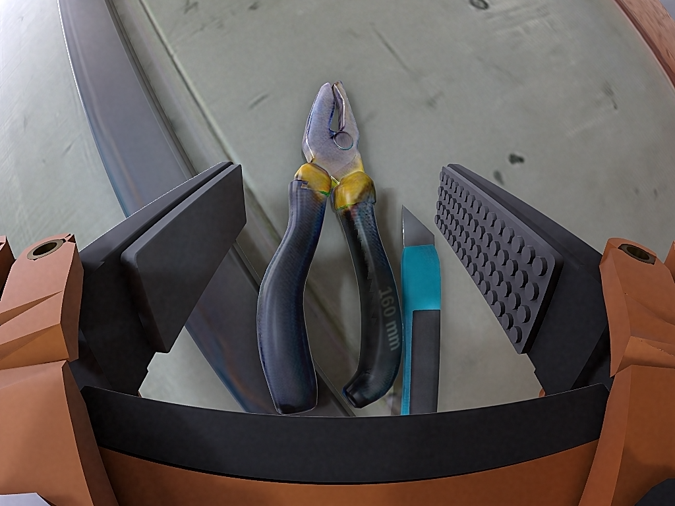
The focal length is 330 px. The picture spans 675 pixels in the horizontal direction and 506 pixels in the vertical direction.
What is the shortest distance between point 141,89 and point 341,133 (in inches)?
4.70

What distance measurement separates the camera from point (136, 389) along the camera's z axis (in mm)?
44

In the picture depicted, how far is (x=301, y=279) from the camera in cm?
14.0

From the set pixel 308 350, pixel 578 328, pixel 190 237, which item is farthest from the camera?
pixel 308 350

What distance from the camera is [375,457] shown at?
0.018 metres

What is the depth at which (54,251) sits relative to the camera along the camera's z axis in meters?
0.031

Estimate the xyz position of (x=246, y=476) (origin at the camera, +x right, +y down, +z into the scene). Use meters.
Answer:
(-0.006, 0.014, 0.016)

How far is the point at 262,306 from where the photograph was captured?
13.5 cm

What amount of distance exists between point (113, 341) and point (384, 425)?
4.1 cm

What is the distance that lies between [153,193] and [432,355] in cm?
16.3

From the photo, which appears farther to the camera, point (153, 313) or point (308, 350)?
point (308, 350)

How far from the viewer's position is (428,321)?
0.154 m

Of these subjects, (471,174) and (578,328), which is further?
(471,174)

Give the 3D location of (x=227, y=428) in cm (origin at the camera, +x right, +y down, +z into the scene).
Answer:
(-0.7, 1.2, 1.9)

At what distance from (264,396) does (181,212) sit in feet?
0.395

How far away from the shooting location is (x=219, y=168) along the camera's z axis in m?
0.089

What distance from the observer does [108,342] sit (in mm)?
38
